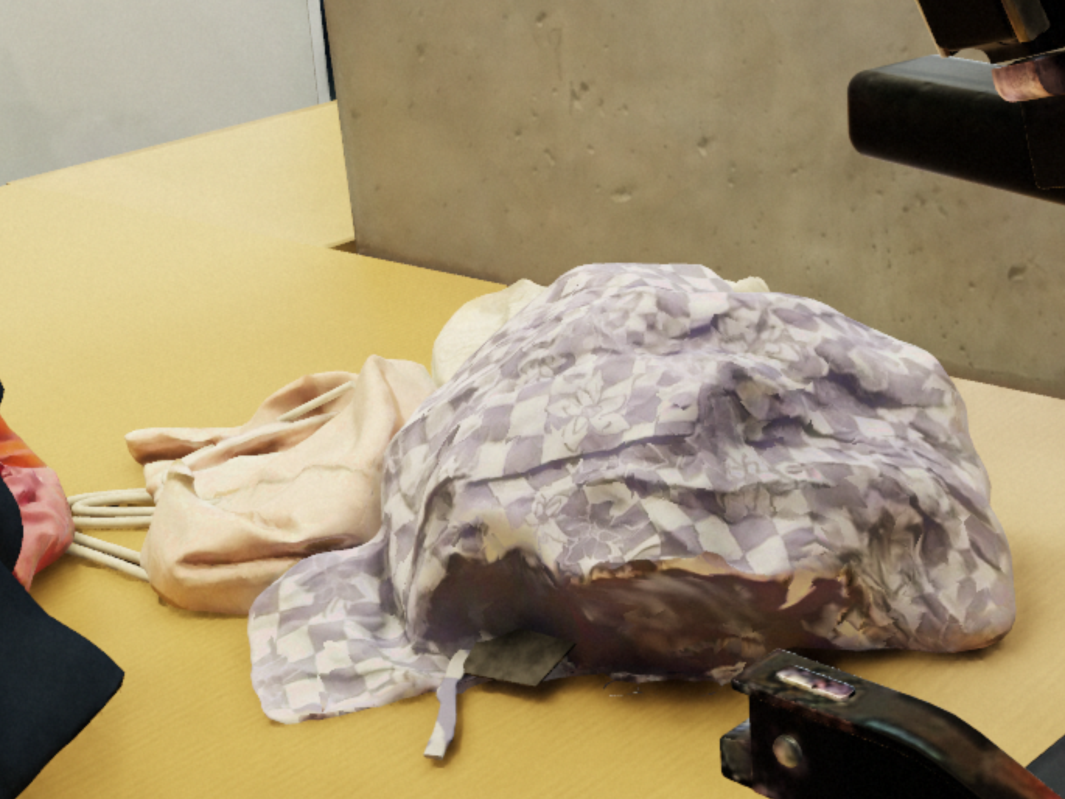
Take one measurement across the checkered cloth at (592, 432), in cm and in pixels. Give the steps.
Actual span ≈ 17.2 cm
Edges: (560, 276), (644, 682)
Apparent span = √((644 − 560)² + (682 − 276)²) = 415 px
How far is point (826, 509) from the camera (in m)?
0.605
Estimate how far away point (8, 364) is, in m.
1.057
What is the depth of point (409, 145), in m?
1.162
